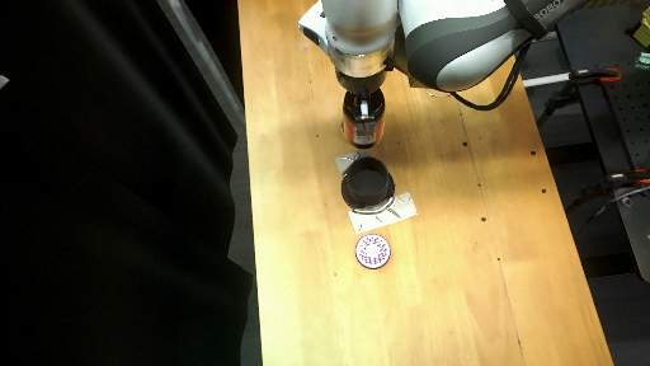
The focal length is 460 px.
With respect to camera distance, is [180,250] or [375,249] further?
[180,250]

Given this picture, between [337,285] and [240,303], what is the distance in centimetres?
84.6

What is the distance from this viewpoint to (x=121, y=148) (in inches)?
38.71

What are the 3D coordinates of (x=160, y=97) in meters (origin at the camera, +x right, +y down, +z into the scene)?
(-0.453, -0.236, 1.257)

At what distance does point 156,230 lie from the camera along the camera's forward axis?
95.3 cm

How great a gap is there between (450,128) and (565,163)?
98.3 centimetres

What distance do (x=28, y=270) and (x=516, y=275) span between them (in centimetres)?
77.2

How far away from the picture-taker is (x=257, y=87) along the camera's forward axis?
1014mm

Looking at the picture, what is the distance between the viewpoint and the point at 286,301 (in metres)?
0.846

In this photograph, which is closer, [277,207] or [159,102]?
[277,207]

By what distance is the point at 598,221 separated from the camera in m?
1.696

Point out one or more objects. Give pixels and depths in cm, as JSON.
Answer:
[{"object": "dark cylindrical holder", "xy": [373, 186], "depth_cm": 90.7}]

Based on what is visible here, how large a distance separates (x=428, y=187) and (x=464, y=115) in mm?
179

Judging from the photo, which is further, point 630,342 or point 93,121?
point 630,342

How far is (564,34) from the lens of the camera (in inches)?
39.91

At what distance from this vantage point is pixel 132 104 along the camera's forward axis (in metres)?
1.039

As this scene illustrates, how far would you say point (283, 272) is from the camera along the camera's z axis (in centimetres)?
86.5

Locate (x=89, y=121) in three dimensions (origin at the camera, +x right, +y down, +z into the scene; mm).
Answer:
(-450, -118, 870)
